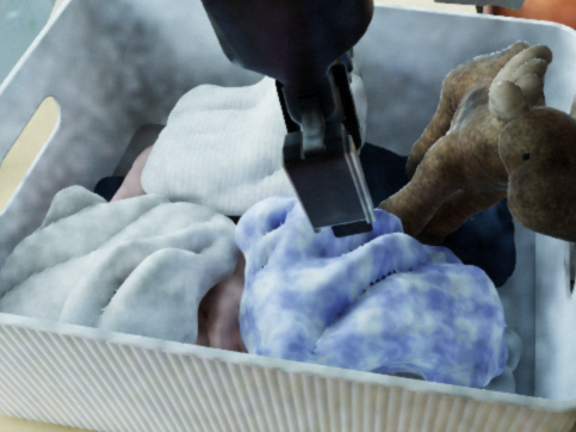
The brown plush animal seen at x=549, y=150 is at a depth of 382 millimeters.
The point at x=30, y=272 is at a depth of 487 millimeters.
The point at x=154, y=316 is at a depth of 422 millimeters.
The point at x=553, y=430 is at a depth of 368 millimeters.
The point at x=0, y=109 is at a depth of 498 millimeters.
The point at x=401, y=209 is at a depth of 496 millimeters.
